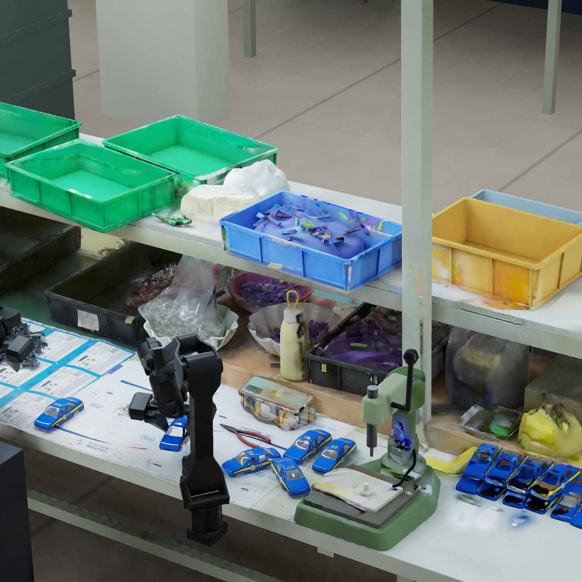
- Depth to the green tray near (101, 185), please.
- 4.32 metres
- How distant is the drinking bottle near (291, 343) from the green tray near (101, 185)?
- 0.70 metres
- Give me the range from the camera to the orange tray near (535, 248).
- 3.89 metres
- Which lies at a shorter distance from the camera: pixel (193, 545) or the drinking bottle near (291, 343)?
- the drinking bottle near (291, 343)
- distance camera pixel (249, 286)
- 4.43 metres
- What's the distance from my viewpoint to pixel (358, 290)?
- 3.85 metres
- Checking: how far is pixel (434, 418) from pixel (410, 387)?
- 0.45 metres
